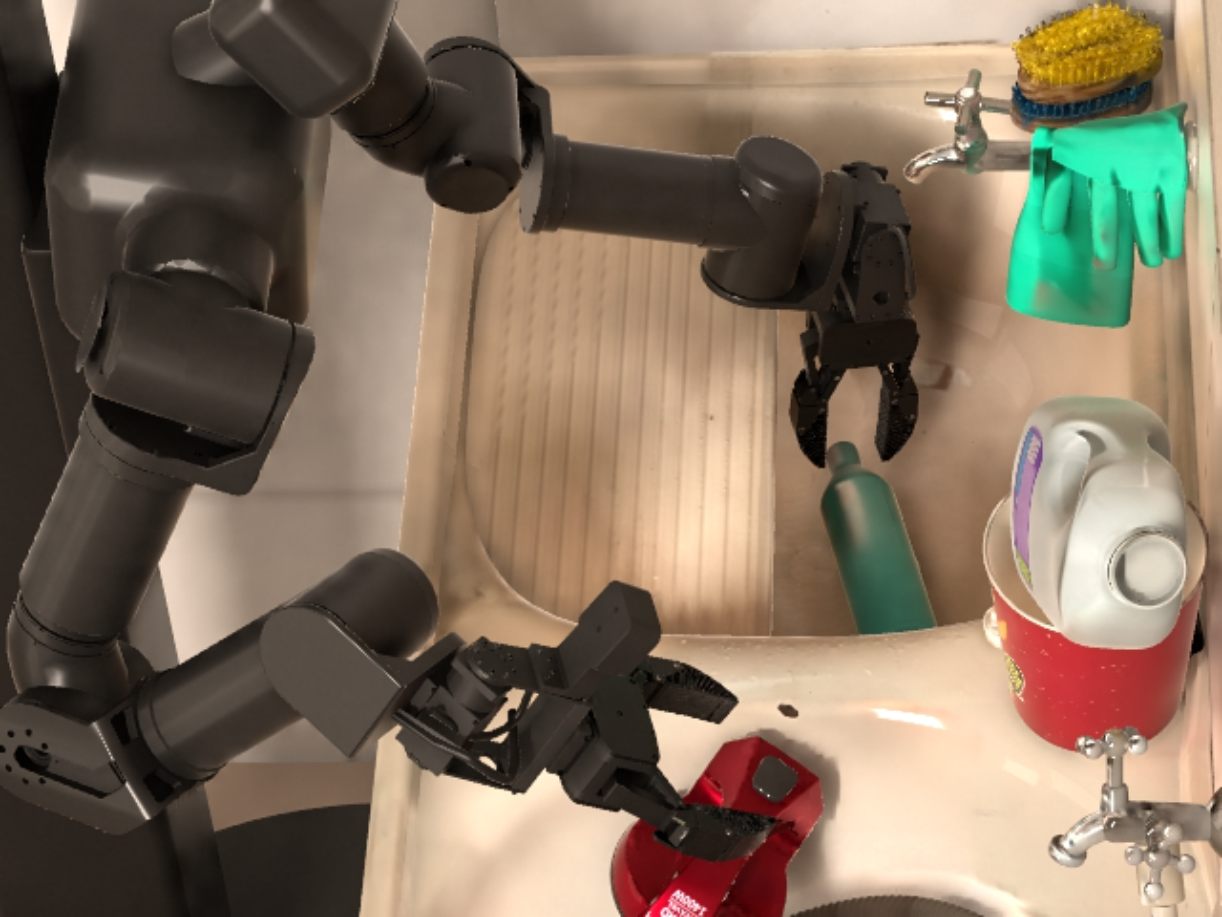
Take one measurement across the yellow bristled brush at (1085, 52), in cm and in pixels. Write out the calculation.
Real size ≈ 12.2 cm
Edges: (1018, 72), (1160, 31)
Size in the image = √((1160 − 1018)² + (72 − 31)²) = 148 px
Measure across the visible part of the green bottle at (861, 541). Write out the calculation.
Real size ≈ 6.3 cm
Edges: (832, 551), (904, 528)
Size in the image = √((904 − 832)² + (551 − 528)²) = 76 px
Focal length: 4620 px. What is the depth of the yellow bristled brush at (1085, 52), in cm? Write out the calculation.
Depth = focal length × real size ÷ size in the image = 4620 × 12.2 ÷ 148 = 380.8 cm
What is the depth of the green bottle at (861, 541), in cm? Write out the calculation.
Depth = focal length × real size ÷ size in the image = 4620 × 6.3 ÷ 76 = 383.0 cm
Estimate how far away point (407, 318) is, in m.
4.152
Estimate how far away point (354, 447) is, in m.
4.283
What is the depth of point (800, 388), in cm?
382.6
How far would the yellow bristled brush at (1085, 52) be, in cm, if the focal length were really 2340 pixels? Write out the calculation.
Depth = focal length × real size ÷ size in the image = 2340 × 12.2 ÷ 148 = 192.9 cm
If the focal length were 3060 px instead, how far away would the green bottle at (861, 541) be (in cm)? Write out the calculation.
Depth = focal length × real size ÷ size in the image = 3060 × 6.3 ÷ 76 = 253.7 cm
